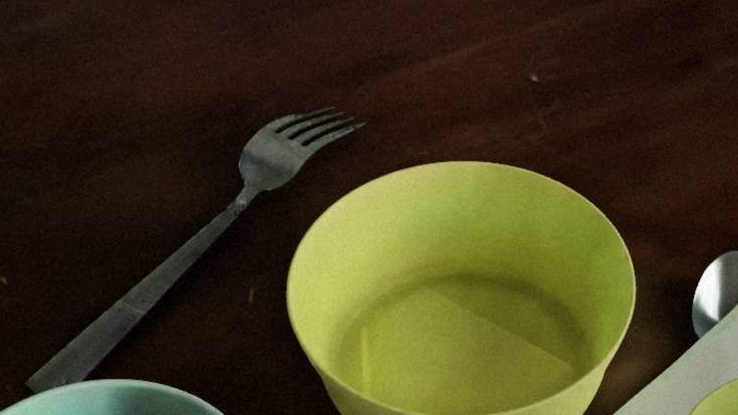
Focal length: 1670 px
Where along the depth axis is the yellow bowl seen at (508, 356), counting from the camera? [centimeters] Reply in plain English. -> 60.8 cm or so.
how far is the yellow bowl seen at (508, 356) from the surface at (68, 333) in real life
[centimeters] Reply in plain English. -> 16.7 cm or so.
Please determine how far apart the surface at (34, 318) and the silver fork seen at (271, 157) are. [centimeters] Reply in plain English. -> Looks like 11.3 cm.
